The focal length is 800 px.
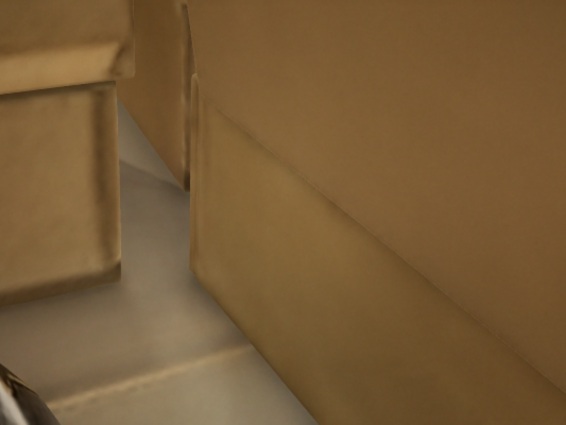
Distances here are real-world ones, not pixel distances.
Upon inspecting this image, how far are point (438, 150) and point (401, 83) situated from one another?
16 millimetres

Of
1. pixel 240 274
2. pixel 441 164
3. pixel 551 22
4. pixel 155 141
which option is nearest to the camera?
pixel 551 22

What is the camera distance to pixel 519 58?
0.455ft

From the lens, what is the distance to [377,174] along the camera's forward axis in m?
0.193

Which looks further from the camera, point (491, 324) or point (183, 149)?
point (183, 149)

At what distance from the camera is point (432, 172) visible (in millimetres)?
173

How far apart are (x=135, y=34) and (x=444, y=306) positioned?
26.0cm

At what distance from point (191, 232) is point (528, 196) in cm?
17.9

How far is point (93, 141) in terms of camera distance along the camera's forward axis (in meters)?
0.274

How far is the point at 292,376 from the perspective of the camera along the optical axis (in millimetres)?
266

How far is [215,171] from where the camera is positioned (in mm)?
279

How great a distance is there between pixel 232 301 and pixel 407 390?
9.8cm

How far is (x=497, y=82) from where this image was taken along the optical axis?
5.73 inches

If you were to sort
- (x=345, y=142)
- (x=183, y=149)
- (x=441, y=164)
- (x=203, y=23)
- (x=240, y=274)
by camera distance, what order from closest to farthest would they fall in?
(x=441, y=164)
(x=345, y=142)
(x=203, y=23)
(x=240, y=274)
(x=183, y=149)

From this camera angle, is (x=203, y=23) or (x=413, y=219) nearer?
(x=413, y=219)

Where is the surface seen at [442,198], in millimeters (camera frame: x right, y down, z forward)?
(35, -3, 174)

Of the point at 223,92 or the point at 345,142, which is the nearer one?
the point at 345,142

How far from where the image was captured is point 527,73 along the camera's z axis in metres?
0.139

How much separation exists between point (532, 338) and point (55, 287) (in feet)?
0.634

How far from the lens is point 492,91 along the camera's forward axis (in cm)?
14.8

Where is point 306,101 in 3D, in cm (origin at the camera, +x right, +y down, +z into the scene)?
(0.6, -2.9, 20.9)

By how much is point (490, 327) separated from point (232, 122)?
0.383 ft

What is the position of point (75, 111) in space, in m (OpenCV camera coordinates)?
(-0.069, -0.034, 0.265)
